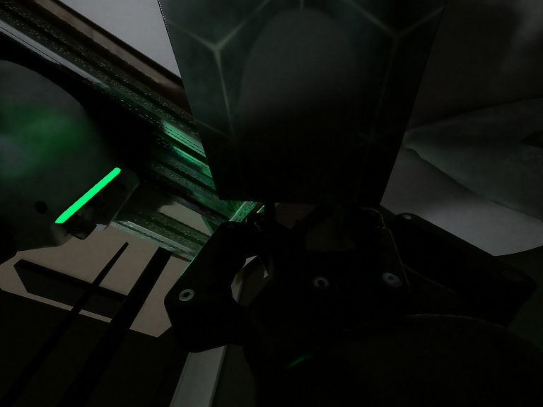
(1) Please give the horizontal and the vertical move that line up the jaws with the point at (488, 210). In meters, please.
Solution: Right 0.261m, then down 0.055m.
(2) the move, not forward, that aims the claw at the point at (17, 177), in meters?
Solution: Left 0.217m, then up 0.022m.
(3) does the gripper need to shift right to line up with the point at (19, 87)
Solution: No.
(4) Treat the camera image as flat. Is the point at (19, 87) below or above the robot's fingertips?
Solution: Above.
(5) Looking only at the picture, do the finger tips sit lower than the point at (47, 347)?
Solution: No.
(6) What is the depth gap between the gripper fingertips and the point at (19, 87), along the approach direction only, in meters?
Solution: 0.051m.
